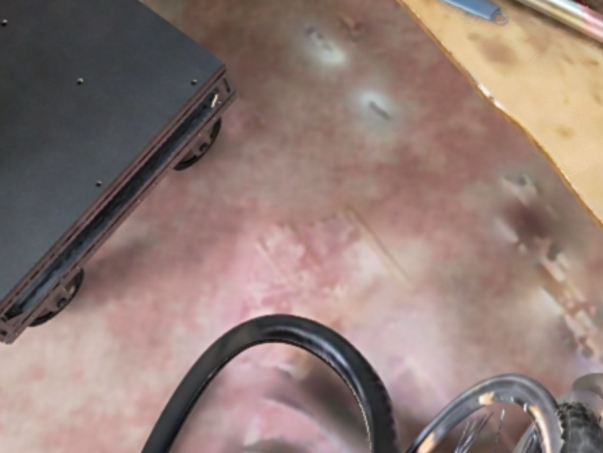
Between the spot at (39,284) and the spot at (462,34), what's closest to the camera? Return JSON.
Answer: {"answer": "spot at (462,34)"}
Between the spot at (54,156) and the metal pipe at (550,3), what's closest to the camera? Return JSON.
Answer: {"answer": "metal pipe at (550,3)"}
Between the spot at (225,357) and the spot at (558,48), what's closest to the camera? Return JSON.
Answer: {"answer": "spot at (558,48)"}
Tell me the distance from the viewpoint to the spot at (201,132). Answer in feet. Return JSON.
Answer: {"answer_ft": 5.6}
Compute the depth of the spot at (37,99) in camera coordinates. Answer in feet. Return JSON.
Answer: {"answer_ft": 5.4}
